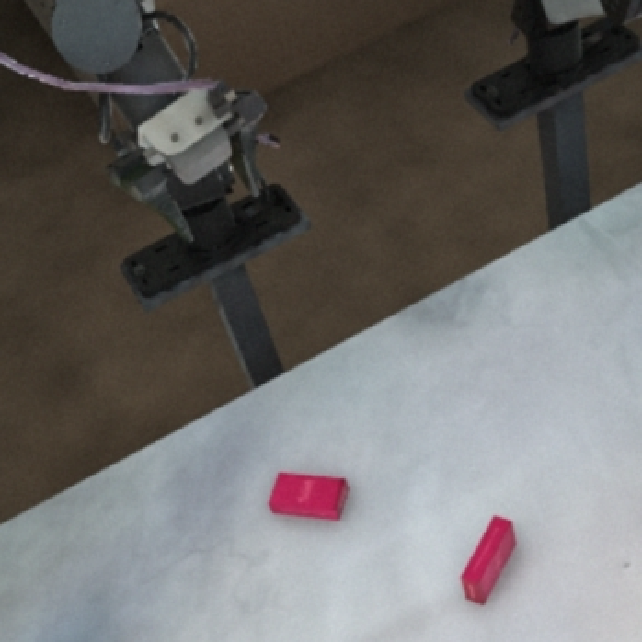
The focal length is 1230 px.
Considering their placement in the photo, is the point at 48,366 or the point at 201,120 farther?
the point at 48,366

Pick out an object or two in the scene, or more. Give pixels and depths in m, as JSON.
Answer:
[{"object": "staple box", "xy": [317, 495], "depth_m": 1.125}]

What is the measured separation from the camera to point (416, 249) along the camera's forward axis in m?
2.212

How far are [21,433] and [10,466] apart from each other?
0.070 m

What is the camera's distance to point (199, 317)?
7.272ft

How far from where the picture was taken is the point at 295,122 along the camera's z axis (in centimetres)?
254.1

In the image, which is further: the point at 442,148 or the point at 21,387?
the point at 442,148

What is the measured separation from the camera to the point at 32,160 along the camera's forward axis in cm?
265.1

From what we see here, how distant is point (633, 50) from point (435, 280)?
0.745 m

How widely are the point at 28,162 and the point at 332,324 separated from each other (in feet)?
2.922

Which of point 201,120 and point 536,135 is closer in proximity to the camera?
point 201,120

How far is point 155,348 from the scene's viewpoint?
2188 mm

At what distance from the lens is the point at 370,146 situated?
2.436 metres

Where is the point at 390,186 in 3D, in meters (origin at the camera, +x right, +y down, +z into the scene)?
(0.132, -0.253, 2.342)

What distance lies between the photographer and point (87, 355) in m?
2.213

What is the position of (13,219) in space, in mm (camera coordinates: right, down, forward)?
(-623, -204, 2528)

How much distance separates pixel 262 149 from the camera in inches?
98.57

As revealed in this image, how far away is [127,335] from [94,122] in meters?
0.670
